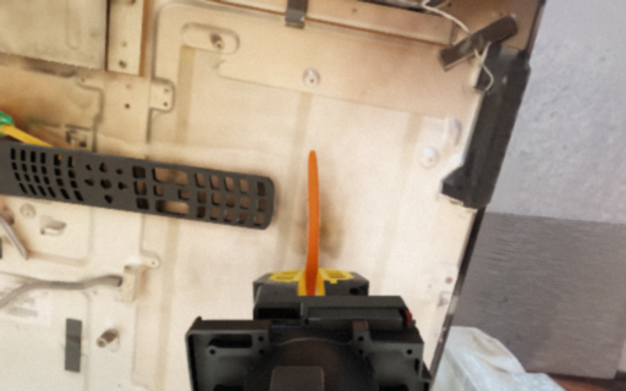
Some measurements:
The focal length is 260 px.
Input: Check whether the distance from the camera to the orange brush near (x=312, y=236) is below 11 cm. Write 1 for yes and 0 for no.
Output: 0
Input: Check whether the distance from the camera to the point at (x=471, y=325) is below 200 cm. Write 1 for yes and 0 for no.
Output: 1
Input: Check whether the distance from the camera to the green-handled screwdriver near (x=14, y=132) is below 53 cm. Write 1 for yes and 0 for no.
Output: 1
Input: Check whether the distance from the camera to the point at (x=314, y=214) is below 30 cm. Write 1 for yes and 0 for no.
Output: 1
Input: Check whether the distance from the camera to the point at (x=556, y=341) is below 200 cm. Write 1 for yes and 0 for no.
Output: 1
